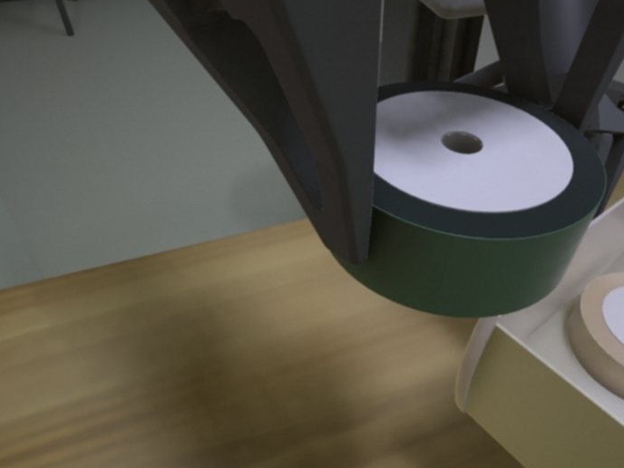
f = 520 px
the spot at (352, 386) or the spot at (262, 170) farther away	the spot at (262, 170)
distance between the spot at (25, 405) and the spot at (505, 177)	38.8 cm
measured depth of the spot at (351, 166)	9.7 cm
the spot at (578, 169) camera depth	12.5 cm
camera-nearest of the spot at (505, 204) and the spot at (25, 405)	the spot at (505, 204)
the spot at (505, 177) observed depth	12.1 cm
